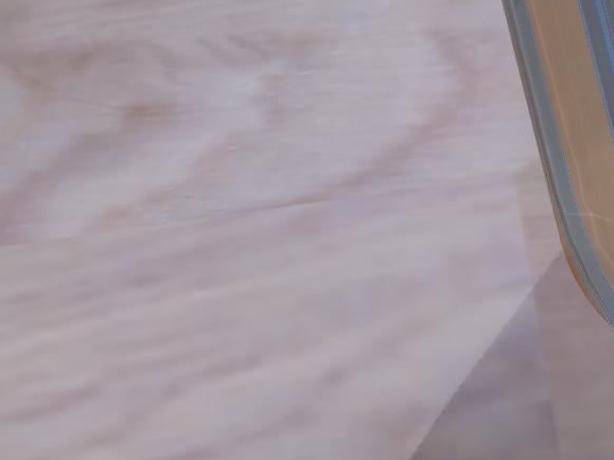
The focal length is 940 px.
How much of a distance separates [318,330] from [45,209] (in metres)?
0.055

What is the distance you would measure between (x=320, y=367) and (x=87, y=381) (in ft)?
0.138

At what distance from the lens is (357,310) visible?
0.169 metres

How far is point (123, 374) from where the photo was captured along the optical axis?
0.169m

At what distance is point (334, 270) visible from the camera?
0.170 meters

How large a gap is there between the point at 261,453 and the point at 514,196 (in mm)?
65

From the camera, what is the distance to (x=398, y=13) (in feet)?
0.575

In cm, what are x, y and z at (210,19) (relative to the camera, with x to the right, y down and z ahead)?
(-1.8, -3.9, 17.6)

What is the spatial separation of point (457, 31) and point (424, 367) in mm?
62

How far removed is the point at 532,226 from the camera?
169mm

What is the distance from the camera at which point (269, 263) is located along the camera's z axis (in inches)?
6.71

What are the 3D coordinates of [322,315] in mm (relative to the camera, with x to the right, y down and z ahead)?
(3, 15, 169)

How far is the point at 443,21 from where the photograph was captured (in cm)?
17.5

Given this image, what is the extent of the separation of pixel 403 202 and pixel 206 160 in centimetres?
3.7

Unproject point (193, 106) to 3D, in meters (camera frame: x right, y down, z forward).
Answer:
(-0.021, -0.023, 0.175)

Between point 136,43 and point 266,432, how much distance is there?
0.075 metres

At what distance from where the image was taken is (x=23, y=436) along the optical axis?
16.8 cm

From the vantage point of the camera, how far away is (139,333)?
0.170m
